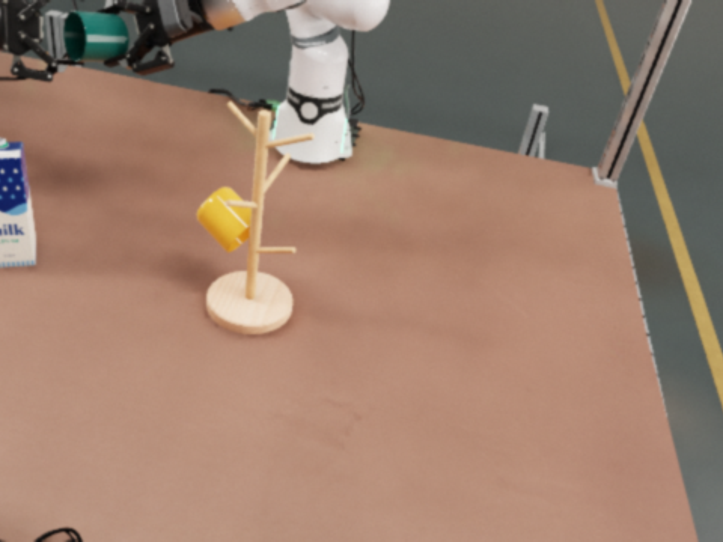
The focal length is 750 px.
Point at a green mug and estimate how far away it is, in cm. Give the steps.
Pixel: (97, 29)
Opposite edges: (63, 36), (129, 36)
Size in the image = 129 - 63 = 66 px
Real size ≈ 10.2 cm
Distance = focal length × real size / size in the image = 750 × 10.2 / 66 = 115.9 cm
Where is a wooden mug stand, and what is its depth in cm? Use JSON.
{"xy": [247, 310], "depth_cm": 114.3}
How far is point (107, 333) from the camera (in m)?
1.104
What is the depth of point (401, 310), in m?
1.214
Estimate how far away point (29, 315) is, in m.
1.118
